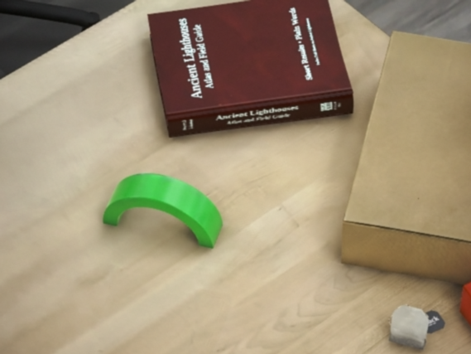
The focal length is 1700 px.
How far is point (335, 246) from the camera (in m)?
2.075
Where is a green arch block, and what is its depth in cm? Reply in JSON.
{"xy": [144, 194], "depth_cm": 204.2}
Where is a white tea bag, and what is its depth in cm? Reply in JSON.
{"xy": [402, 321], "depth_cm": 195.6}
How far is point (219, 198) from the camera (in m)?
2.127
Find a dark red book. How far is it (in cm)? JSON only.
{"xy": [239, 65], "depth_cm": 222.1}
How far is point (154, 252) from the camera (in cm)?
207.4
